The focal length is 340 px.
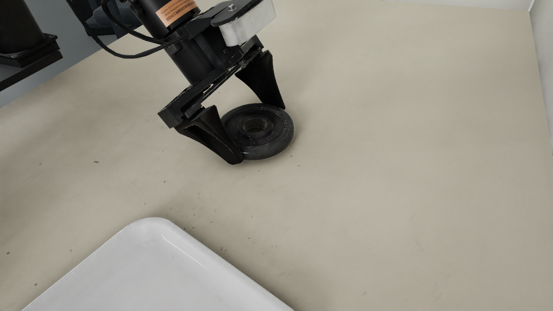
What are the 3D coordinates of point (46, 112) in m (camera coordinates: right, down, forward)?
(-0.333, -0.063, 0.495)

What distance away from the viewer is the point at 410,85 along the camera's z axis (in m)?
0.47

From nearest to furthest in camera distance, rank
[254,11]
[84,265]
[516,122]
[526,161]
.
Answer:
[84,265]
[254,11]
[526,161]
[516,122]

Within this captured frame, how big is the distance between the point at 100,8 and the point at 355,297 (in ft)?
6.88

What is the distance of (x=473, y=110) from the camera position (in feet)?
1.37

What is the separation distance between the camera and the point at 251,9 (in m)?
0.31

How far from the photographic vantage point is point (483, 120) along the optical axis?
1.323ft

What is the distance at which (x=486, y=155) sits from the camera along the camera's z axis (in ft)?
1.18

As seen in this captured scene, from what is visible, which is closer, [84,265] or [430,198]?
[84,265]

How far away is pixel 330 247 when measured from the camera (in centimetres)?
29.5

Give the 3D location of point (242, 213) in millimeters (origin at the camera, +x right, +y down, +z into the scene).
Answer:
(-32, 56, 330)

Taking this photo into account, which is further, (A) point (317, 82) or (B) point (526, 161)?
(A) point (317, 82)

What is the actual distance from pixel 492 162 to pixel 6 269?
1.553ft

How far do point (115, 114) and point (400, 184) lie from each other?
38.1cm

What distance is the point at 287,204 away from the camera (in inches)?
13.12

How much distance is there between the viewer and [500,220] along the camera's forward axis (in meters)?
0.30

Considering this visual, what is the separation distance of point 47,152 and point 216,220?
0.841 feet
